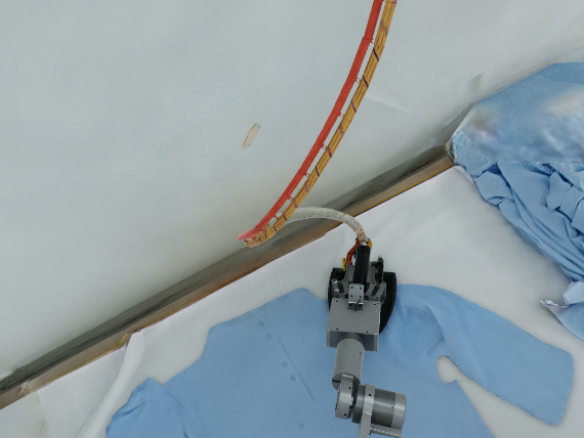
Out of the surface at x=556, y=246 and the hose @ x=273, y=226, closest to the camera is the hose @ x=273, y=226.
The picture puts the surface at x=335, y=281 at a depth of 1.32m.
From the lens, the surface at x=298, y=364 is about 1.37m away.
From the lens, the surface at x=416, y=298 is about 1.43m away.
The distance from the camera to the surface at x=219, y=418 is 1.32m.
